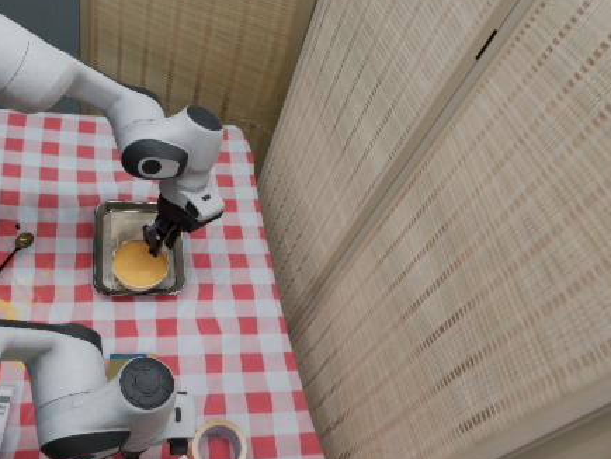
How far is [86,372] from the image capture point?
71.1cm

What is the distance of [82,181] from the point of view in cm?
130.5

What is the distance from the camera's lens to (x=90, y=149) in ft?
4.483

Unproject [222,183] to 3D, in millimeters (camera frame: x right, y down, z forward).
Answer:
(-215, -119, 1437)

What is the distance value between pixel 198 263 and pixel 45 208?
36.7cm

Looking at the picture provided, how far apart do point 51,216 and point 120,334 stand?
326 mm

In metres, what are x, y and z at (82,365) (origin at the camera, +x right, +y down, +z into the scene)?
(-0.290, 0.177, 0.712)

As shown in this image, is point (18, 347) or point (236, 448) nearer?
point (18, 347)

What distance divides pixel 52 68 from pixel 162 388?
18.25 inches

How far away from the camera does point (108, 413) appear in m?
0.677

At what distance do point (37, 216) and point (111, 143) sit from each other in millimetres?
283

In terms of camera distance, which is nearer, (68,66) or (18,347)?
(18,347)

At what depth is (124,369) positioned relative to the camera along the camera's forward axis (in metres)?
0.694

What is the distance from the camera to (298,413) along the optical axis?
3.787ft

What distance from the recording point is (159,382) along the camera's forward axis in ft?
2.307

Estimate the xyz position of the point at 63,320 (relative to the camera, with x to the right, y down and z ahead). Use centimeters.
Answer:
(-48.8, 18.4, 110.5)

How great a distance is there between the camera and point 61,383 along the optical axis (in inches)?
27.17

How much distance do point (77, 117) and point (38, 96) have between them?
2.280 feet

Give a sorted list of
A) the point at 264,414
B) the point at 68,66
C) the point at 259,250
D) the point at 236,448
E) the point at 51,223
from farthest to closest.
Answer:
the point at 259,250 → the point at 51,223 → the point at 264,414 → the point at 236,448 → the point at 68,66

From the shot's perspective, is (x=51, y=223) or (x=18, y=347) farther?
(x=51, y=223)

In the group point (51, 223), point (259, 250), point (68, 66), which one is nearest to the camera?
point (68, 66)

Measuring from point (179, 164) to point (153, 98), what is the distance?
14.3 centimetres

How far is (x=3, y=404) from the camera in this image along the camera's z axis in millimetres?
971
